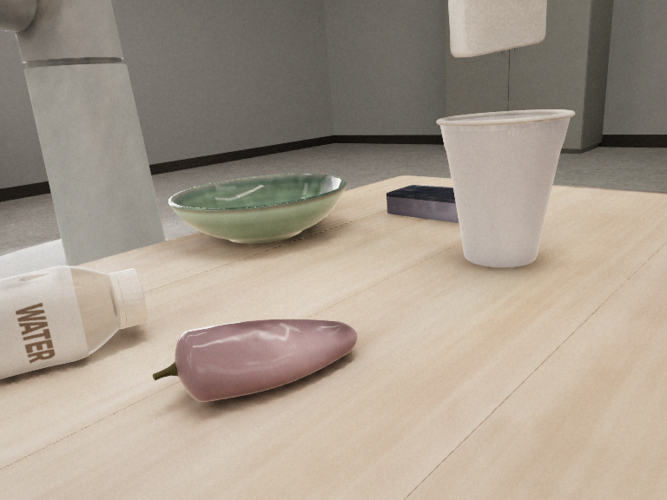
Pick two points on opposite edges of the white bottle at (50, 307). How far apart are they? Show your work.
True size ≈ 6.3 cm
Edges: (42, 269), (64, 363)
Size in pixels = √((64 − 42)² + (363 − 269)²) = 97 px
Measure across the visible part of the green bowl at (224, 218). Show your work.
True size ≈ 16.9 cm
Edges: (179, 216), (338, 202)
Size in pixels = √((338 − 179)² + (216 − 202)²) = 160 px
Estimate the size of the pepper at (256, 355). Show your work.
True size ≈ 11.1 cm
Edges: (155, 372), (357, 339)
Size in pixels = √((357 − 155)² + (372 − 339)²) = 205 px
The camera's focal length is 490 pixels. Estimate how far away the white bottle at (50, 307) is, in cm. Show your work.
Distance = focal length × true size ÷ size in pixels = 490 × 6.3 ÷ 97 = 31.8 cm
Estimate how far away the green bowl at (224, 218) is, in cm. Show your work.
Distance = focal length × true size ÷ size in pixels = 490 × 16.9 ÷ 160 = 51.8 cm
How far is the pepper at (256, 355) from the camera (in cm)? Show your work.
Distance = focal length × true size ÷ size in pixels = 490 × 11.1 ÷ 205 = 26.5 cm
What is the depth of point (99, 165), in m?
0.80
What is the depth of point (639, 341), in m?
0.28
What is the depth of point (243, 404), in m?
0.26
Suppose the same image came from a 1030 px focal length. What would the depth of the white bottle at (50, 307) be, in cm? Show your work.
Distance = focal length × true size ÷ size in pixels = 1030 × 6.3 ÷ 97 = 66.9 cm
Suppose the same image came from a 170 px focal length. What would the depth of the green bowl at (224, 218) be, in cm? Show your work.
Distance = focal length × true size ÷ size in pixels = 170 × 16.9 ÷ 160 = 18.0 cm
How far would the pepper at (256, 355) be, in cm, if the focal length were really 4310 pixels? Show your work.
Distance = focal length × true size ÷ size in pixels = 4310 × 11.1 ÷ 205 = 233.4 cm
